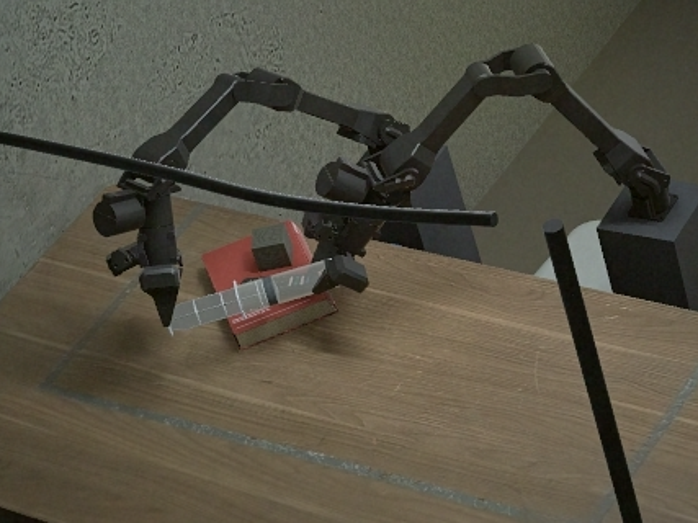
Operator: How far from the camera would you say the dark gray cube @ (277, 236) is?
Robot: 416 centimetres
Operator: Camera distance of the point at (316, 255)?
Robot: 403 centimetres
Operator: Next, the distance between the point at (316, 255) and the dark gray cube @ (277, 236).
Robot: 15 centimetres
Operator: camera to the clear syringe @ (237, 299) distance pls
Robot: 399 centimetres
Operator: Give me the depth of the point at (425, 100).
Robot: 537 centimetres
